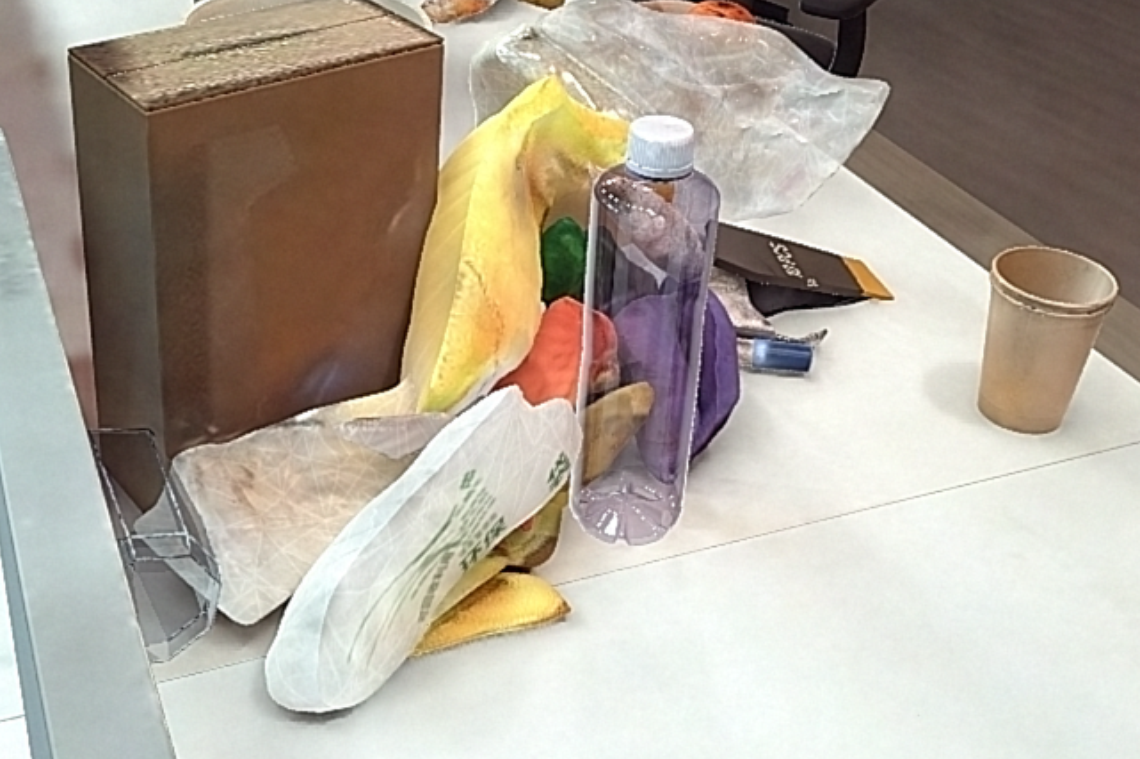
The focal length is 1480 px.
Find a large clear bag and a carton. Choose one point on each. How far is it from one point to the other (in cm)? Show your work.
Large clear bag: pixel (754, 166), depth ≈ 101.0 cm
Carton: pixel (271, 295), depth ≈ 75.7 cm
Difference in the image plane ≈ 30.3 cm
Depth difference = 101.0 − 75.7 = 25.3 cm
Distance = √(difference in the image plane² + depth difference²) = √(30.3² + 25.3²) = 39.5 cm
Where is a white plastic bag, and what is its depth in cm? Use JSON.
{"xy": [306, 525], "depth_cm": 76.3}
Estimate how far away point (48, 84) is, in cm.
133.1
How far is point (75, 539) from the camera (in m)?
0.266
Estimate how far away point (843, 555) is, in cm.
80.4
